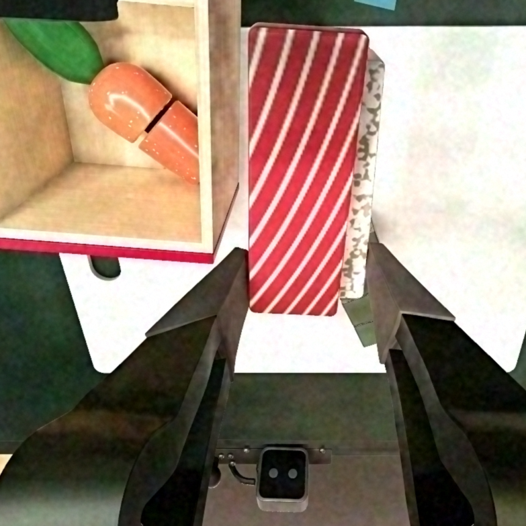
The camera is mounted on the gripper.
Input: The toy vegetable located at x=171, y=130: nearer than 0.2 m to the end effector's fingertips?
A) Yes
B) No
Output: A) Yes
